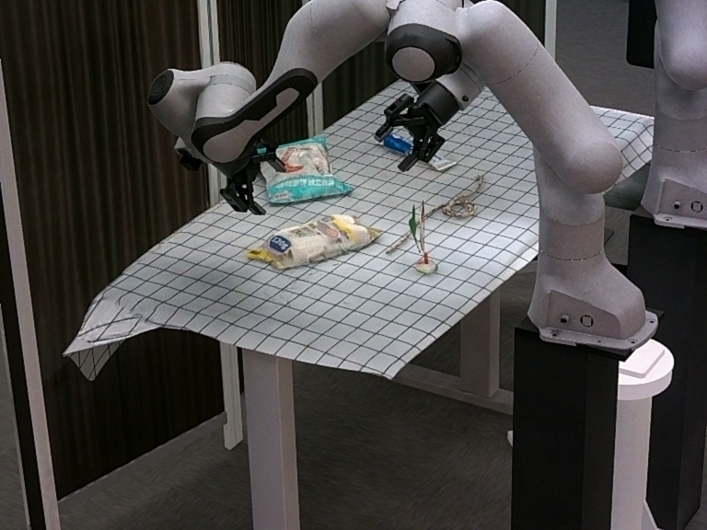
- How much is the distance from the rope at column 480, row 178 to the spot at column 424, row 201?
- About 0.5 feet, straight-line.
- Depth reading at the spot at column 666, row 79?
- I'd say 11.0 feet.
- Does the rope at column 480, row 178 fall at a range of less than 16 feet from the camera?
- yes
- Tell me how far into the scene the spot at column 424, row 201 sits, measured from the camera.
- Somewhere near 11.6 feet.
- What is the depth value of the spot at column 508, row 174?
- Estimated at 11.9 feet.
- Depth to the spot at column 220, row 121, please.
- The depth is 9.6 feet.
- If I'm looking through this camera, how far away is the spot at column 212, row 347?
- It's roughly 12.9 feet from the lens.
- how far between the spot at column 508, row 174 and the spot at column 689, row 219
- 1.4 feet or so.
